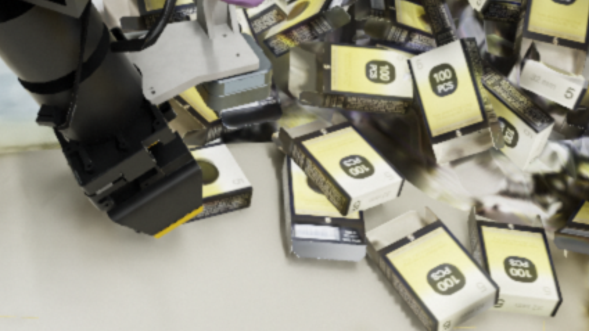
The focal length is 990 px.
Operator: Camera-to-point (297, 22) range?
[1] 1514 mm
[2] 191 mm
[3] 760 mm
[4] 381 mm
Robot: [3] 760 mm
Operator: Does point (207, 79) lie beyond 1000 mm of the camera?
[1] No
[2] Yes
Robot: [1] No
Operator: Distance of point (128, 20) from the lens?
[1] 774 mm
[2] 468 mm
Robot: [1] 774 mm
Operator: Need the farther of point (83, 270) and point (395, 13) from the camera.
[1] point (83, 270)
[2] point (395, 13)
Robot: [2] point (395, 13)
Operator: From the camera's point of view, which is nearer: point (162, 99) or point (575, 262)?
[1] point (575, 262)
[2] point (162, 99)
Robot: [2] point (162, 99)
